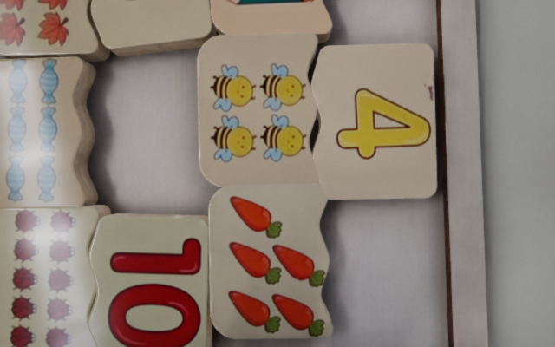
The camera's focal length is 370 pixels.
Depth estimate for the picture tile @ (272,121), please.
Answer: About 85 mm.
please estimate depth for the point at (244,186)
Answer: It's about 85 mm away.
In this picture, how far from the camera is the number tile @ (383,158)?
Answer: Somewhere near 84 mm.
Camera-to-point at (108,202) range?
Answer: The camera is 93 mm from the point at (108,202).
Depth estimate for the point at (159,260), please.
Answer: I'd estimate 85 mm.
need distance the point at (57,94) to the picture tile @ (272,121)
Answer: Roughly 51 mm in a straight line.
